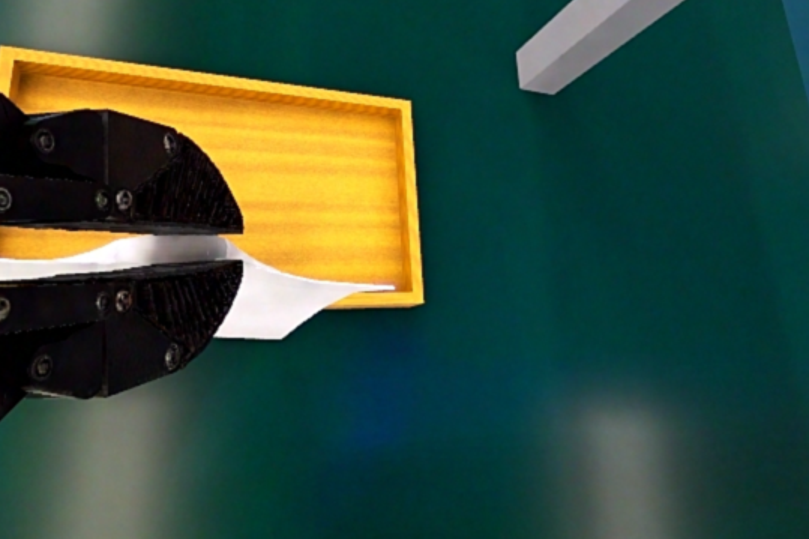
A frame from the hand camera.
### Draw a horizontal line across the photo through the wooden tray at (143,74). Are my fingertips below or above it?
below

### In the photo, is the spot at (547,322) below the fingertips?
yes

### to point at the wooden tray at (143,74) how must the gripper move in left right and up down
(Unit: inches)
left: 5.0 inches; up: 4.4 inches

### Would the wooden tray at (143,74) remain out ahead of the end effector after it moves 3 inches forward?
yes

